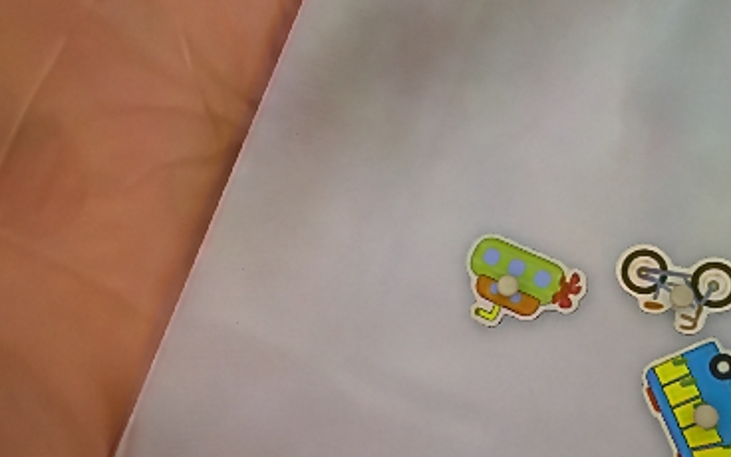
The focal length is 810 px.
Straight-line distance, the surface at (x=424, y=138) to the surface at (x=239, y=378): 18.9 cm.
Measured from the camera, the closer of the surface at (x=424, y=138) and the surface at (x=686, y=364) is the surface at (x=686, y=364).
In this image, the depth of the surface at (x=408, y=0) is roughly 54.1 cm.
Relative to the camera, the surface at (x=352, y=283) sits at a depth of 50.7 cm.
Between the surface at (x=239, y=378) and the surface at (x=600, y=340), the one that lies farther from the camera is the surface at (x=239, y=378).
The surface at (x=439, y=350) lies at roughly 47.6 cm from the camera.
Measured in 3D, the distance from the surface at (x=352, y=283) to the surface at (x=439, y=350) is 7.1 cm.
